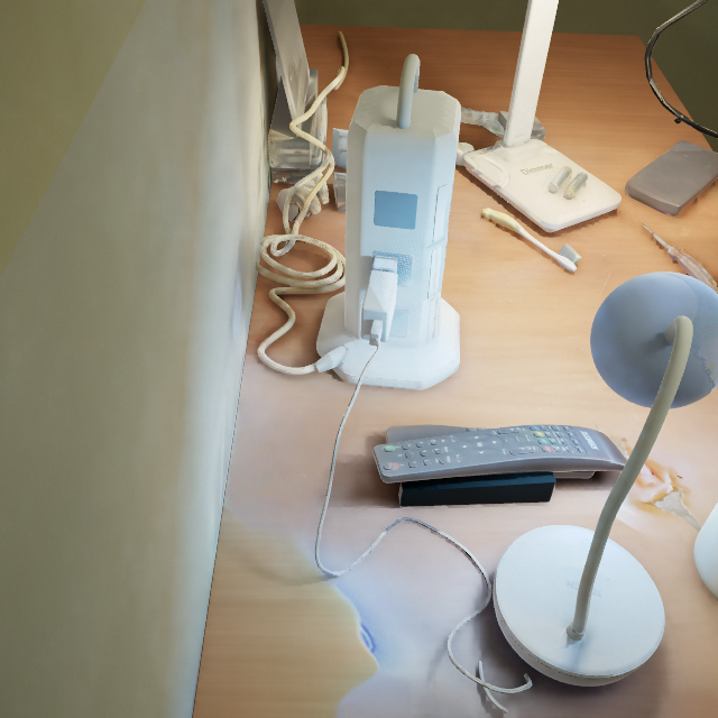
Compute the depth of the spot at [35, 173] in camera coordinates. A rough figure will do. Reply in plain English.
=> In this image, the depth of the spot at [35, 173] is roughly 0.24 m.
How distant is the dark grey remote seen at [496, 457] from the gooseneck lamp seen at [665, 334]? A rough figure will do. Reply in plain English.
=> The dark grey remote seen at [496, 457] lies at a distance from the gooseneck lamp seen at [665, 334] of about 0.19 m.
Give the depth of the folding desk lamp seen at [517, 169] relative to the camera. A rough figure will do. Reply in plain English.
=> Along the camera's viewing axis, the folding desk lamp seen at [517, 169] is 0.99 m out.
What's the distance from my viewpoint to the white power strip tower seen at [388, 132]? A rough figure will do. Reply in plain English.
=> The white power strip tower seen at [388, 132] has a depth from the camera of 0.59 m.
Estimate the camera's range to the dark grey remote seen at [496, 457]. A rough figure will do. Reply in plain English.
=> The z-distance from the camera to the dark grey remote seen at [496, 457] is 0.62 m.
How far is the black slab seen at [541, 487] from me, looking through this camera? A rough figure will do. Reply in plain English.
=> In this image, the depth of the black slab seen at [541, 487] is roughly 0.63 m.
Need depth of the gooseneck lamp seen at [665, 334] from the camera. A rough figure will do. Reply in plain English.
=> Along the camera's viewing axis, the gooseneck lamp seen at [665, 334] is 0.48 m out.
